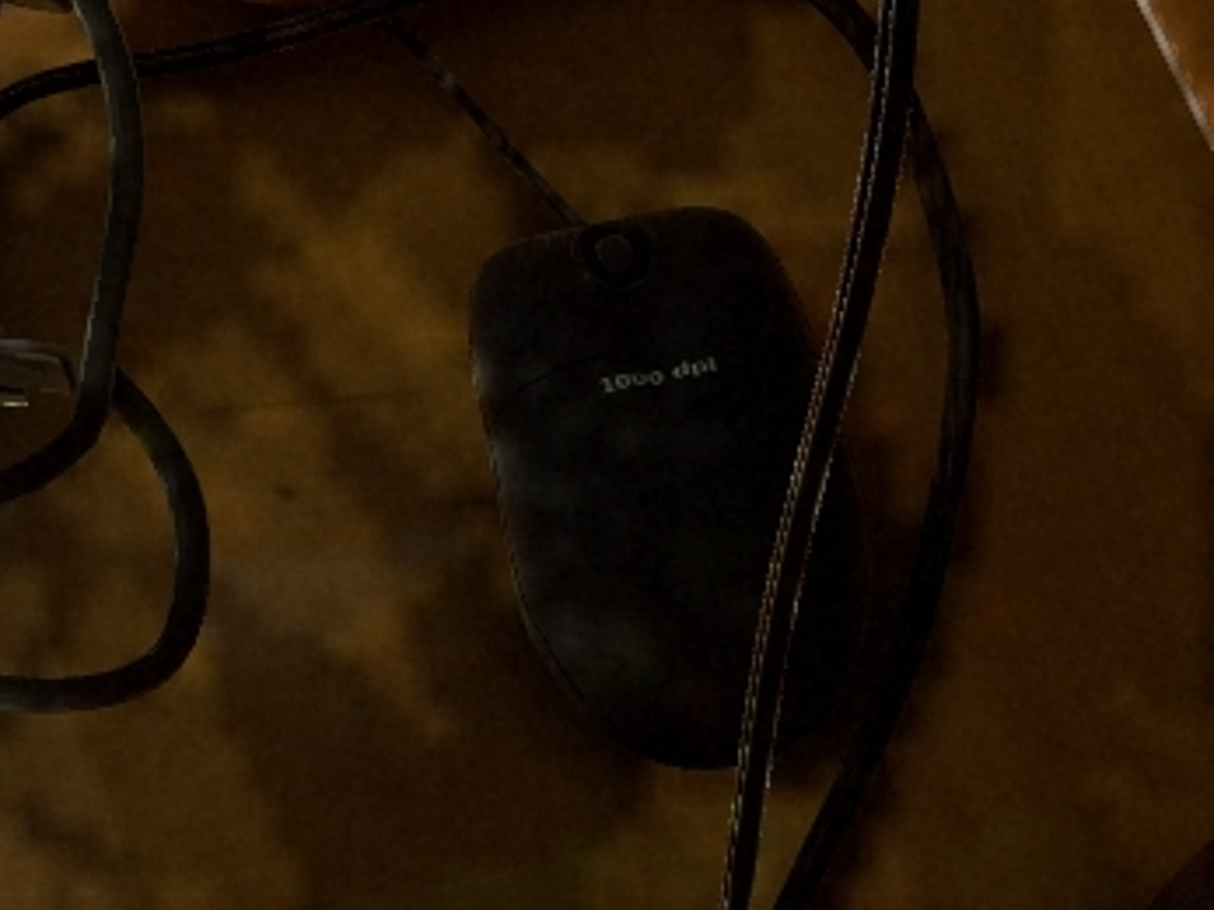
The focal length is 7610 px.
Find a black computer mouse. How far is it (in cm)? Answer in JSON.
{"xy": [676, 477], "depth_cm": 121.8}
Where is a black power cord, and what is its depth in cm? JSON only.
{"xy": [890, 110], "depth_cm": 87.2}
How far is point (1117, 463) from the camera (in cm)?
124.6
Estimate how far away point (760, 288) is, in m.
1.250
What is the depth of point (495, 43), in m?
1.330
